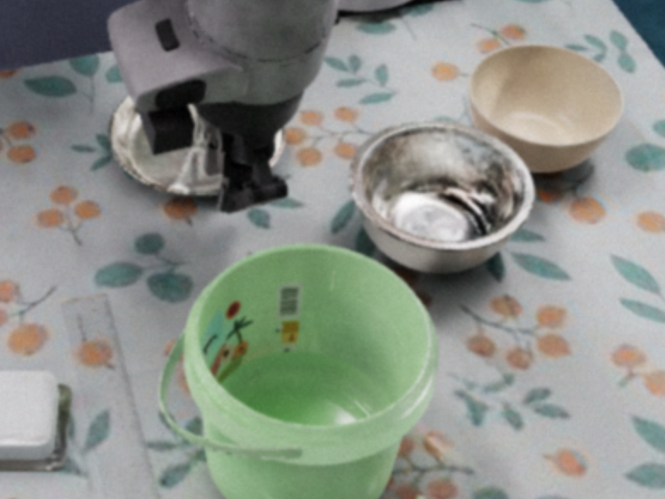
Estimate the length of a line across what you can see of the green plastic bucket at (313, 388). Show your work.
Actual span ≈ 13.8 cm
Opposite edges: (186, 323), (403, 436)
Apparent span = √((403 − 186)² + (436 − 323)²) = 245 px
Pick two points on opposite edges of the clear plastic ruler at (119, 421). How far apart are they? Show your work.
Actual span ≈ 3.2 cm
Opposite edges: (90, 429), (138, 417)
Apparent span = √((138 − 90)² + (429 − 417)²) = 49 px
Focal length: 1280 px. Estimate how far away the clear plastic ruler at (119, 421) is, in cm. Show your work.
Depth = focal length × actual span / apparent span = 1280 × 3.2 / 49 = 83.6 cm
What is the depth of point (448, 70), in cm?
107.5
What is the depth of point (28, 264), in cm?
92.5
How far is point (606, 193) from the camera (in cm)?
98.3
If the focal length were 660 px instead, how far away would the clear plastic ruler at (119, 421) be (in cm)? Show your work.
Depth = focal length × actual span / apparent span = 660 × 3.2 / 49 = 43.1 cm
